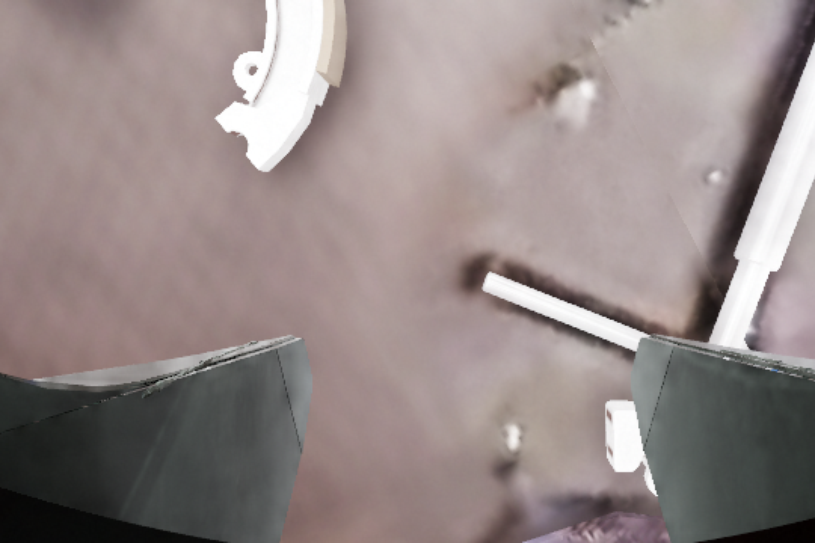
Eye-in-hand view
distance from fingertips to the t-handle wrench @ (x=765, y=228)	15cm
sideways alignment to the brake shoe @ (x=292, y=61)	5cm to the left
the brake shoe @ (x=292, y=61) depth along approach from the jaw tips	13cm
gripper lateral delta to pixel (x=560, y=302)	3cm to the right
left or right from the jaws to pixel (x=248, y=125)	Left
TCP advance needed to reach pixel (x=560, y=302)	10cm
